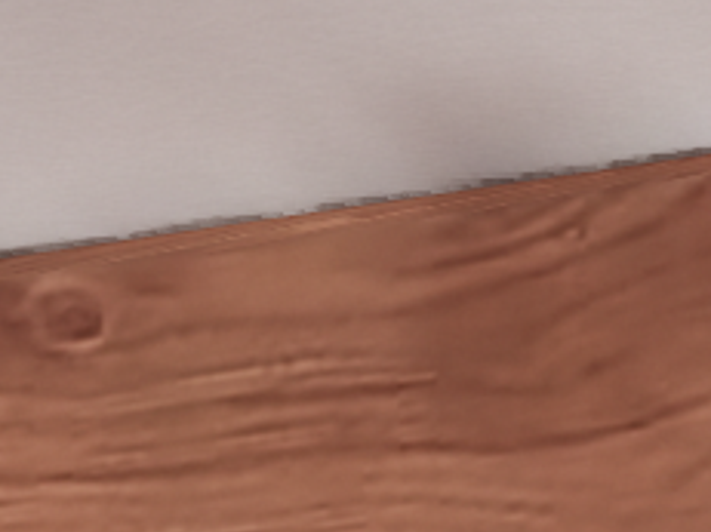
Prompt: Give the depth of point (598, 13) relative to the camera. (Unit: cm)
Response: 28.2

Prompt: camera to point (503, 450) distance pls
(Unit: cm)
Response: 34.5

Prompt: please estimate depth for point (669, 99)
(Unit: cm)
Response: 32.6

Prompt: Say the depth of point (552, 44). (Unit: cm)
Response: 29.4

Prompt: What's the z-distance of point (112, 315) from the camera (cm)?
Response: 37.0

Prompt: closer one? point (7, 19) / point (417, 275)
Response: point (7, 19)

